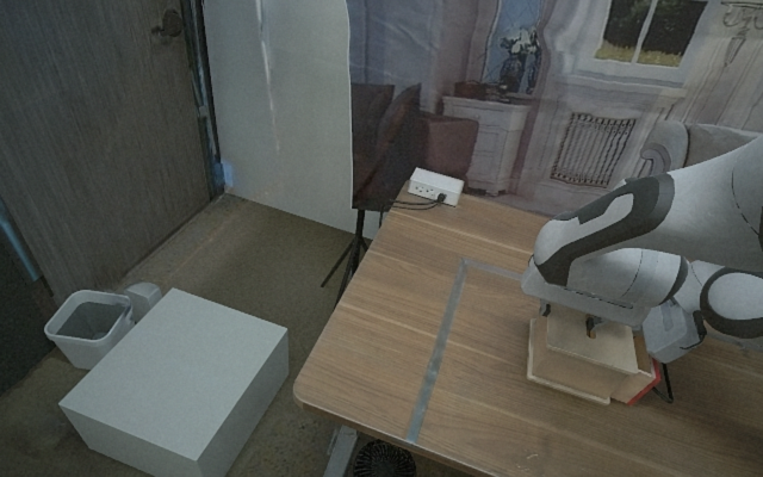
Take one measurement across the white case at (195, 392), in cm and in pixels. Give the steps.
True size ≈ 52.3 cm
Edges: (117, 343), (253, 429)
Apparent size = √((253 − 117)² + (429 − 343)²) = 161 px
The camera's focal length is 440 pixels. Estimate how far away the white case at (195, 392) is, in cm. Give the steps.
Distance = focal length × true size / apparent size = 440 × 52.3 / 161 = 142.9 cm
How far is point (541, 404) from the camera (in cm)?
78.4
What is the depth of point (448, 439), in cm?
71.6
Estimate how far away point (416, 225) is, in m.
1.122
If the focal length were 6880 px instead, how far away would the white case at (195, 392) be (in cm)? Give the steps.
Distance = focal length × true size / apparent size = 6880 × 52.3 / 161 = 2234.9 cm
